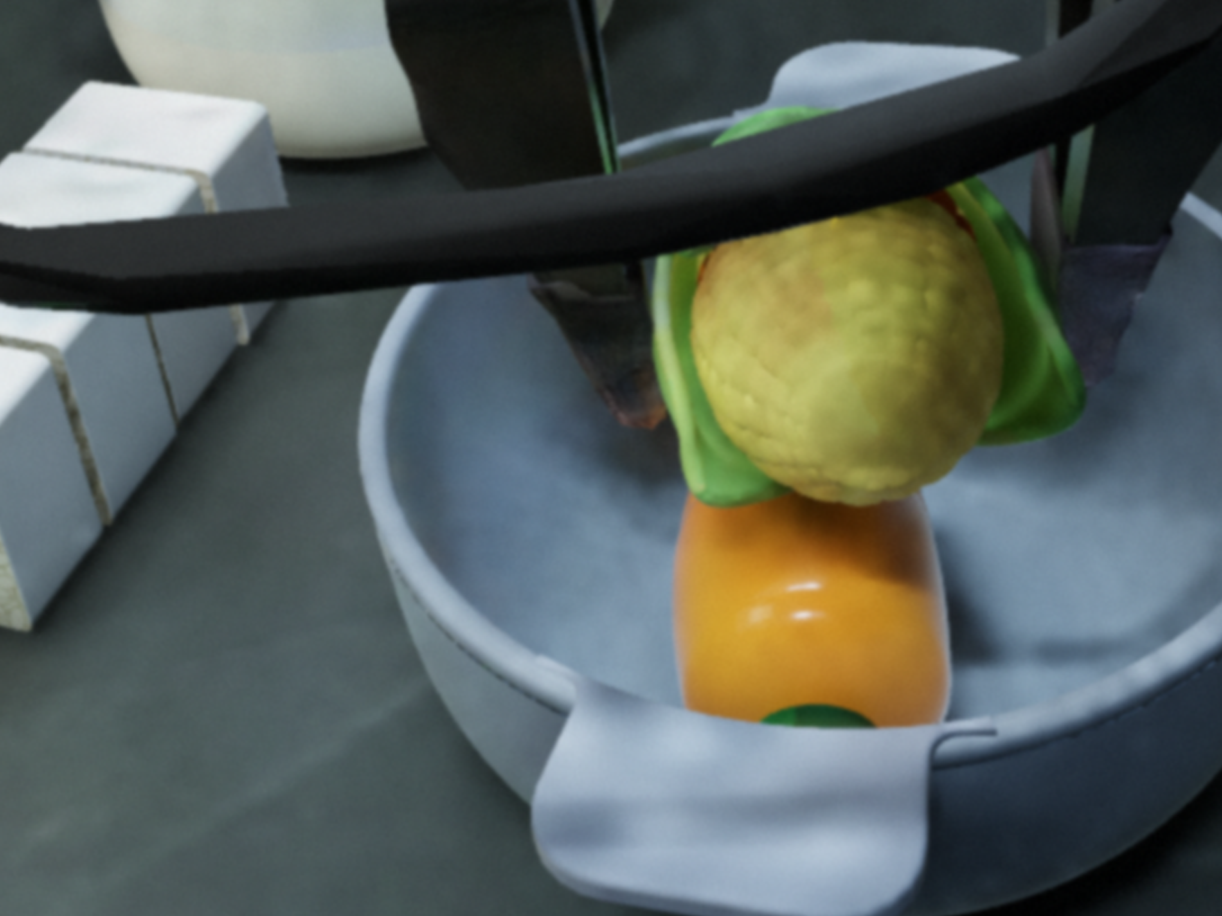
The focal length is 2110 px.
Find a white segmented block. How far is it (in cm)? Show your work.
Location: (241, 142)
Opposite edges: (36, 133), (279, 163)
Span in the image = sqrt((279 - 36)**2 + (163 - 133)**2) = 245 px
Real span ~ 4.1 cm
Distance = focal length * real span / span in the image = 2110 * 4.1 / 245 = 35.3 cm
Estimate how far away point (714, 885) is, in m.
0.202
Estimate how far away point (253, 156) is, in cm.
35.7
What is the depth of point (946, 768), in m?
0.216
